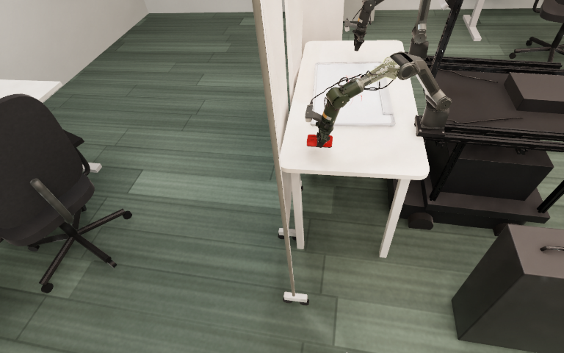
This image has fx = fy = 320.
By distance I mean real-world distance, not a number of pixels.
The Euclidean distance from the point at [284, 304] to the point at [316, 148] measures 2.9 feet.
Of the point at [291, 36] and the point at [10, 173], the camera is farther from the point at [291, 36].
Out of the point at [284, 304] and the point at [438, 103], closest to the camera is the point at [438, 103].
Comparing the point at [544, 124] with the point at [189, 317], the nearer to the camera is the point at [544, 124].
